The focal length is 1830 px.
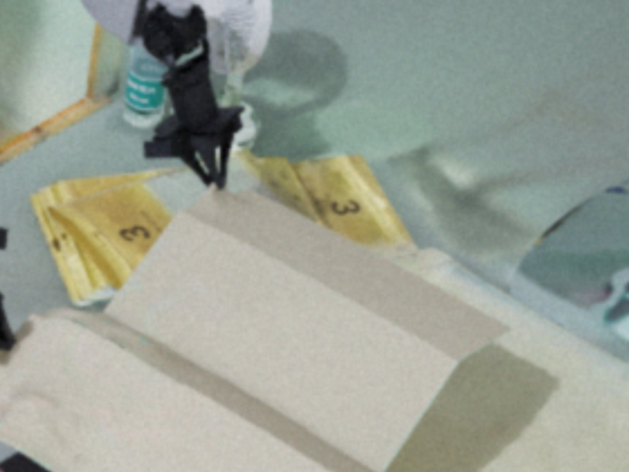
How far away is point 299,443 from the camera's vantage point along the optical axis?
2.051 meters

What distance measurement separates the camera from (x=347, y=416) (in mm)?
2181

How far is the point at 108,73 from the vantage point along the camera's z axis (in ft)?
9.489

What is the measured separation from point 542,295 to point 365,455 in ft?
2.113

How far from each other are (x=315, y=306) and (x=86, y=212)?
19.97 inches

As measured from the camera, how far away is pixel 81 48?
294.8 centimetres

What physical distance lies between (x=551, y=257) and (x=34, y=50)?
0.919m

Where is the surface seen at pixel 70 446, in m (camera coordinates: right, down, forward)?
(-0.270, 0.232, 2.004)

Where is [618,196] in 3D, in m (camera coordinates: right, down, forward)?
(0.487, -0.062, 2.955)

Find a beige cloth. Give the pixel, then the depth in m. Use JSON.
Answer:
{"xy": [263, 423], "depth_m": 2.053}

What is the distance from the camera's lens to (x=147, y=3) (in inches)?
90.11

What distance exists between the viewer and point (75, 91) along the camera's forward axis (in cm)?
300.3

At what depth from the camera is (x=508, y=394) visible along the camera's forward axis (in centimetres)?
251.6

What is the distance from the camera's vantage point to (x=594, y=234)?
2.861 meters
